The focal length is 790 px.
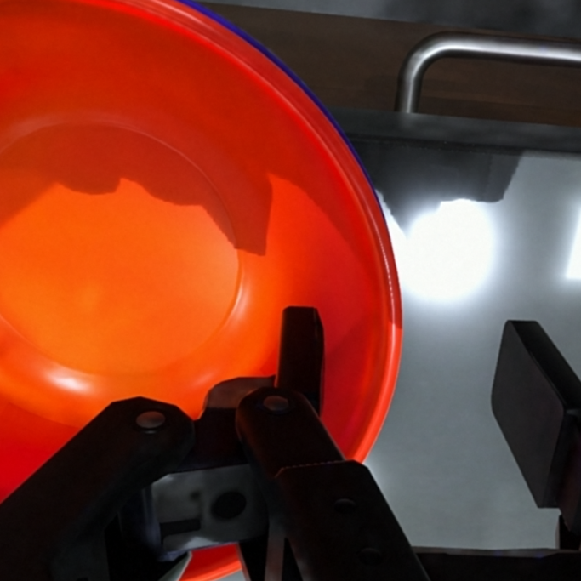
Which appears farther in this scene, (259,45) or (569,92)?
(569,92)

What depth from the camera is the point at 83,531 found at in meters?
0.094

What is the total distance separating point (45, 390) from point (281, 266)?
0.073 m

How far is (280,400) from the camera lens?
12.0 centimetres

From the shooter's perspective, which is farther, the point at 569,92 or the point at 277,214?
the point at 569,92

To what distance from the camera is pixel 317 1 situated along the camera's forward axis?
1.050 meters

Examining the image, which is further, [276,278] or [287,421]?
[276,278]

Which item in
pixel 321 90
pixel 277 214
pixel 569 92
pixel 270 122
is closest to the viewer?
pixel 270 122

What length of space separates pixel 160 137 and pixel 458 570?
133 millimetres

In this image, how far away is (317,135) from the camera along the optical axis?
14.9cm

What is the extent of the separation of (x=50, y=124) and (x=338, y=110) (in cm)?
8.0

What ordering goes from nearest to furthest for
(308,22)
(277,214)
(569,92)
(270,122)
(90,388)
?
(270,122), (277,214), (90,388), (569,92), (308,22)

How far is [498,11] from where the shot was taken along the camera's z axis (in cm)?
105.6

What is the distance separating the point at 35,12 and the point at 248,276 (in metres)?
0.080

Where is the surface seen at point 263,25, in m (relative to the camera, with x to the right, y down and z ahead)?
(-0.024, -0.238, 0.728)

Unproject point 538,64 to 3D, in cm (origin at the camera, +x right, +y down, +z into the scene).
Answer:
(9.1, -8.3, 29.1)

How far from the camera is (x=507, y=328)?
0.162m

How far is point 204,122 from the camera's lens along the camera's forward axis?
18.7 cm

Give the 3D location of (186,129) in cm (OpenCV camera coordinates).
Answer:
(-2.4, -3.8, 19.1)

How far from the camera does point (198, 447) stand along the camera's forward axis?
11.8 cm

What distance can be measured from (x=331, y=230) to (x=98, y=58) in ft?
0.205

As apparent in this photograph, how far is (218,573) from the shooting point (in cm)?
18.6

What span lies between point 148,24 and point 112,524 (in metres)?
0.093
